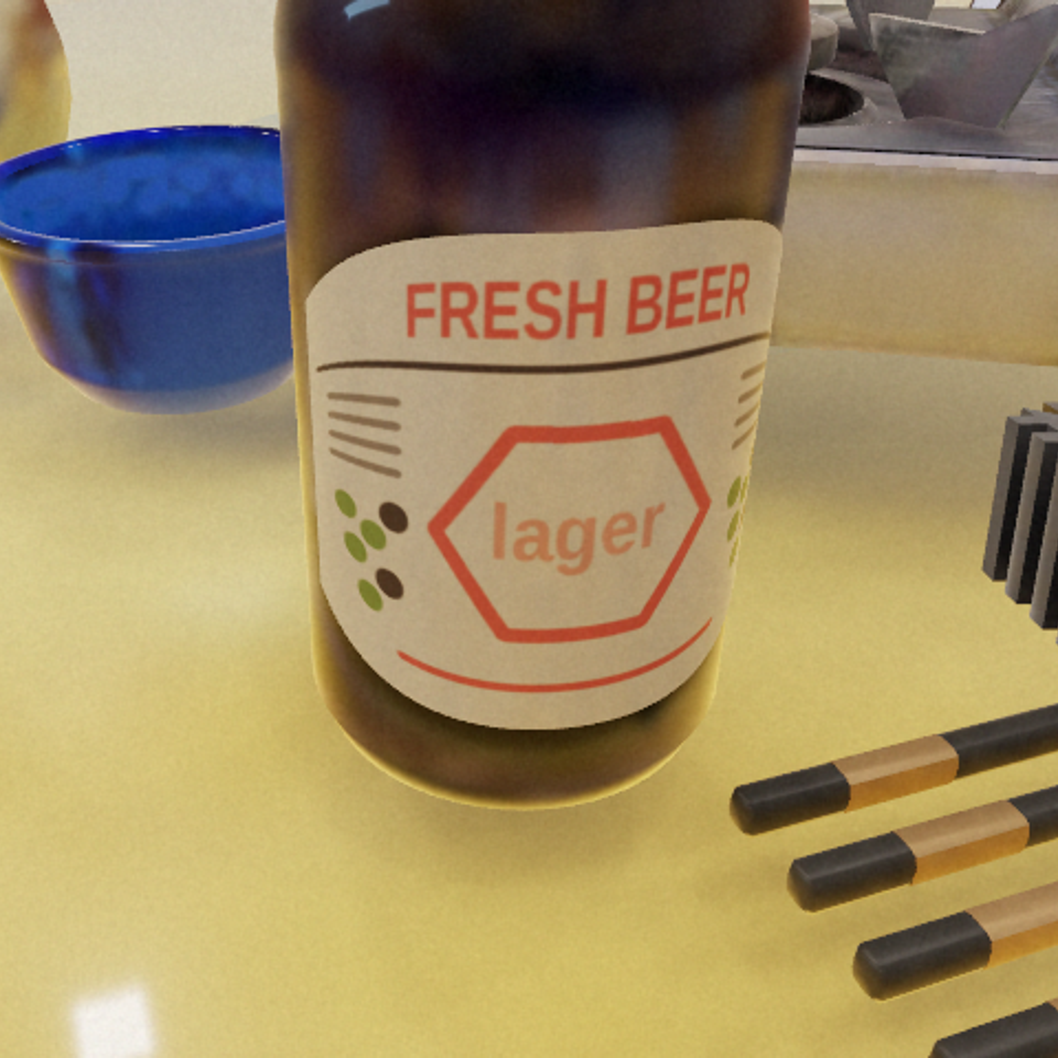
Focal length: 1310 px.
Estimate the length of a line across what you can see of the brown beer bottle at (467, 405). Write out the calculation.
True size: about 6.8 cm
Edges: (297, 405), (759, 405)
Size in the image = 759 - 297 = 462 px
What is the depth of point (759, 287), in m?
0.18
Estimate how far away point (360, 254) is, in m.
0.17
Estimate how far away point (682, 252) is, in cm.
16.6
